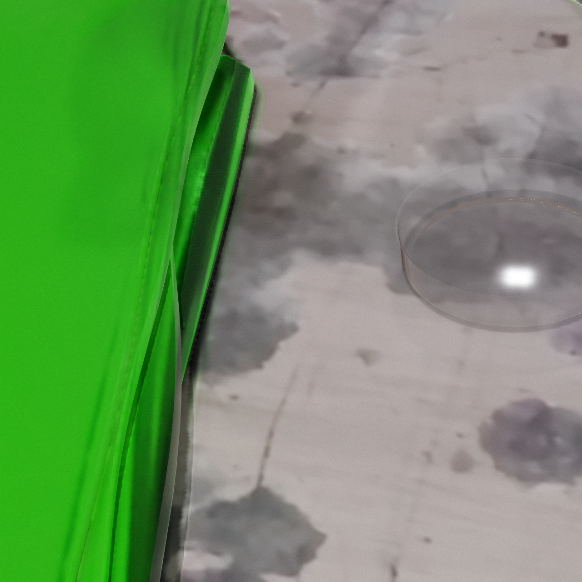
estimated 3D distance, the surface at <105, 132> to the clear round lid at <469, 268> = 0.12m.
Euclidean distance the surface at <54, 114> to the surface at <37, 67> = 0.03m.
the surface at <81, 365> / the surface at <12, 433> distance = 0.03m.
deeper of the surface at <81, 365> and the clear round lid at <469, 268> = The clear round lid at <469, 268>.
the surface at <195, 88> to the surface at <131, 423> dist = 0.15m.
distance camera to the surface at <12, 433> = 0.46m.
